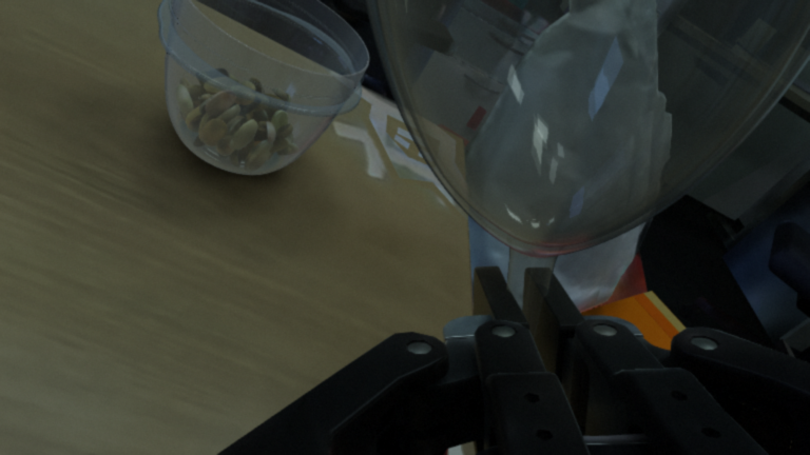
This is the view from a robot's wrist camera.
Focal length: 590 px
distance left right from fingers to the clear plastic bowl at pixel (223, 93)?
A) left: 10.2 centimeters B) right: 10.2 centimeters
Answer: A
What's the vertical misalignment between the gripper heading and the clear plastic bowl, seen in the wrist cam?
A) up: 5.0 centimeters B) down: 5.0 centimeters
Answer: A
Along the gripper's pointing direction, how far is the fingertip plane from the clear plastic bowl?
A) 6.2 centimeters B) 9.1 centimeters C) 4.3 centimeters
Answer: B
